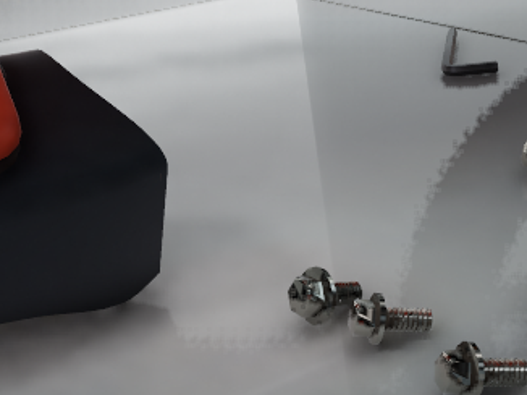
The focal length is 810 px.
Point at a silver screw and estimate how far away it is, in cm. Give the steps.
Location: (362, 316)
Edges: (347, 325), (420, 308)
Size in pixels = sqrt((420 - 347)^2 + (325 - 308)^2) = 75 px
Real size: about 1.7 cm
Depth = focal length * real size / size in pixels = 810 * 1.7 / 75 = 18.4 cm
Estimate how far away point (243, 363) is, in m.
0.186
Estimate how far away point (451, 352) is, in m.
0.162
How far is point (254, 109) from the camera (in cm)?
37.1
